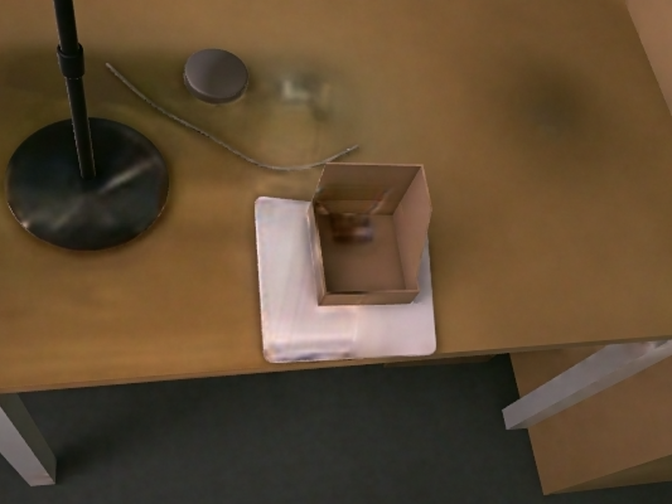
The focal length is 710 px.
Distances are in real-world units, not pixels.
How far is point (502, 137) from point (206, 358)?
607 mm

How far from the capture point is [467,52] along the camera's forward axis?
1229 mm

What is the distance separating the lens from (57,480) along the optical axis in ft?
4.81

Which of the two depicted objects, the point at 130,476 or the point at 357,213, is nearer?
the point at 357,213

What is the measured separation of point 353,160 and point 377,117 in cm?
9.7

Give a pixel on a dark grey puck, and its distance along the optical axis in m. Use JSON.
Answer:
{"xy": [214, 87], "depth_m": 1.042}

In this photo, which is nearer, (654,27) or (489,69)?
(489,69)

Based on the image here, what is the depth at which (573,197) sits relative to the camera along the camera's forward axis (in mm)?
1131

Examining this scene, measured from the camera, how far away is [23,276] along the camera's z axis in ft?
2.86

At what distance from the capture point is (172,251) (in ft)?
3.06

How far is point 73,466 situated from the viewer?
4.873ft

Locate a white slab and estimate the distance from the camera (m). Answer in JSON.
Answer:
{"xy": [399, 332], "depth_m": 0.943}

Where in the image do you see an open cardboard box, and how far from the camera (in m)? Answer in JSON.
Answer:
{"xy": [380, 252], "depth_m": 0.989}

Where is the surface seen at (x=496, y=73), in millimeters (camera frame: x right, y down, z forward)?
(278, -309, 1221)

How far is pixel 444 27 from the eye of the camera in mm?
1245

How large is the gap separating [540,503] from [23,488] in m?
1.15

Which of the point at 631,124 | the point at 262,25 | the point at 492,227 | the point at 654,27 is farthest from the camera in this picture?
the point at 654,27

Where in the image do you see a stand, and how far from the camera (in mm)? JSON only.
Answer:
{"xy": [109, 183], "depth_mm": 931}

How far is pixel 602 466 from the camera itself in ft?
4.83

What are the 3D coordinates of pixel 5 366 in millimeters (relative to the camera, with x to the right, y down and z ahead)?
(-382, 132, 819)

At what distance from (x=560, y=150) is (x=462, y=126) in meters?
0.17
